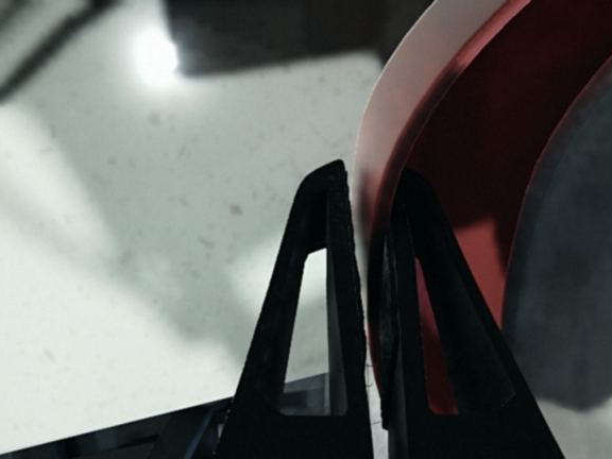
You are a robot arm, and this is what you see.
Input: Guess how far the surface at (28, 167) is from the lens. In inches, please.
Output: 7.1 in
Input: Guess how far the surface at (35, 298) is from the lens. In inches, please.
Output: 7.8 in
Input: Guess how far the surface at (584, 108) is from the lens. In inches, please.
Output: 3.8 in
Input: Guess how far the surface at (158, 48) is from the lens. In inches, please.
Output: 6.9 in
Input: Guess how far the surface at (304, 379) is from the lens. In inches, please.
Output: 40.6 in
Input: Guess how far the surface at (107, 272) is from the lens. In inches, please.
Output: 7.9 in
